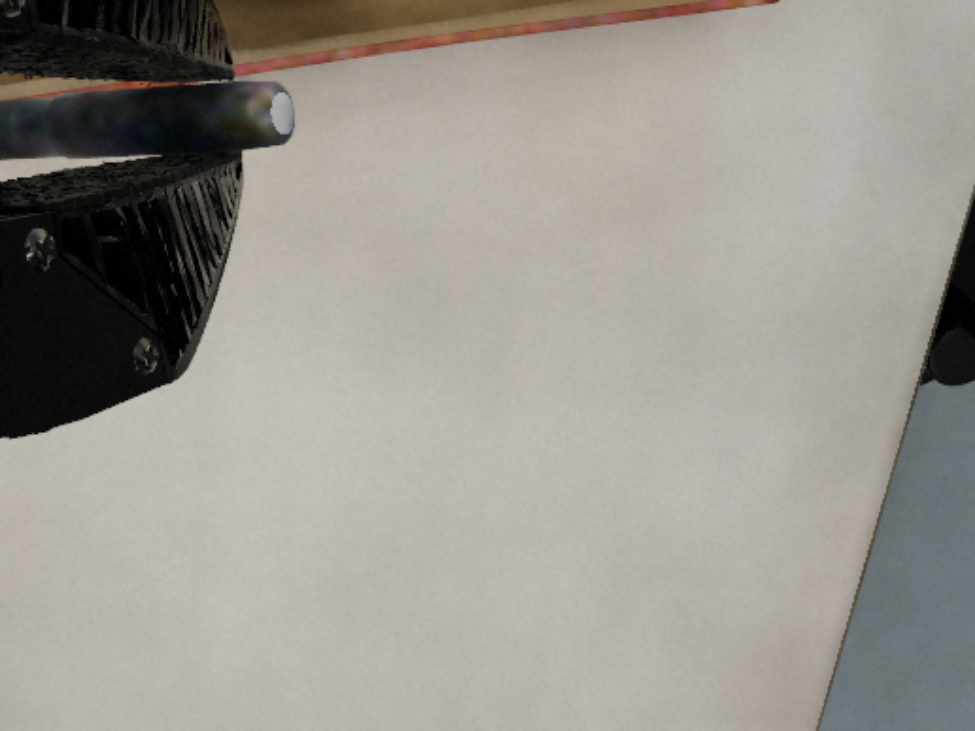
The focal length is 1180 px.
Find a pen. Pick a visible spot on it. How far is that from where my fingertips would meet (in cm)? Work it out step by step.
Where the fingertips would meet: pixel (212, 116), depth ≈ 19.7 cm
Pen: pixel (65, 118), depth ≈ 18.8 cm
Ahead = object depth − fingertip depth = 18.8 − 19.7 = -0.9 cm
Right of the fingertips ≈ -2.0 cm
Down from the fingertips ≈ 0.2 cm
Straight-line distance = √(ahead² + right² + down²) = √((-0.9)² + (-2.0)² + 0.2²) = 2.2 cm
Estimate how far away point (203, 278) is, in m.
0.167
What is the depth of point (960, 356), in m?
0.901
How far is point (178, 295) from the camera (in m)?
0.158
